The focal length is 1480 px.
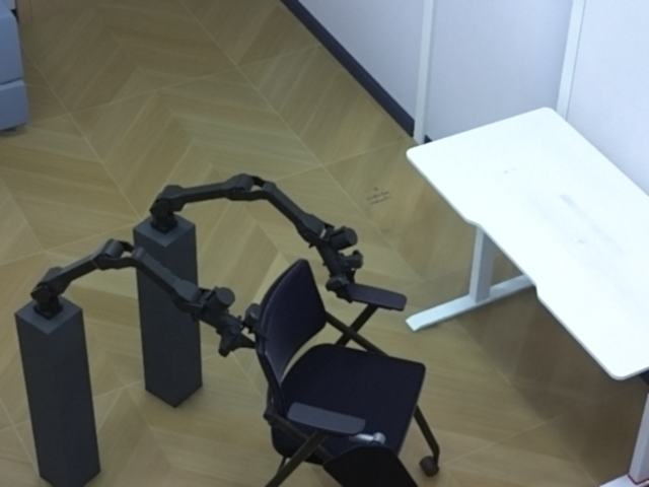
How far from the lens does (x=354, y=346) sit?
5.295 meters

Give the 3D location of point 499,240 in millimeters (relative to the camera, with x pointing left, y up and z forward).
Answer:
(-548, 8, 4623)

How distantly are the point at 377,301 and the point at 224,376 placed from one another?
2.959 feet

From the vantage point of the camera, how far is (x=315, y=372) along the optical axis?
177.87 inches

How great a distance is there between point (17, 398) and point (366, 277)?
1.376 meters

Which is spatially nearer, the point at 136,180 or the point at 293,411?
the point at 293,411

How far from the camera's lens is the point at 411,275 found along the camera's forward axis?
5.593 metres

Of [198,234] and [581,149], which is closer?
[581,149]

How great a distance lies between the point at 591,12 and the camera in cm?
484.0

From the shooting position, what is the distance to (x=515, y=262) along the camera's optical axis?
179.36 inches

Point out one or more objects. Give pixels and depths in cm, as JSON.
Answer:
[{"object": "black chair", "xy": [362, 407], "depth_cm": 440.6}]

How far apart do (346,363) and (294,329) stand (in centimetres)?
23.7

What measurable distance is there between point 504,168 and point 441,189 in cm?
24.5

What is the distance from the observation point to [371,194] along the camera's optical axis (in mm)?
5960

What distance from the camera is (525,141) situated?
5.024m

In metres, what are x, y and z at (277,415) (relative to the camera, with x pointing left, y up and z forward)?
(0.135, -0.491, 4.216)

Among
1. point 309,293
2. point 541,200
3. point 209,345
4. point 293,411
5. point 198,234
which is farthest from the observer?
point 198,234

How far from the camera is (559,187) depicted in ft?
15.871
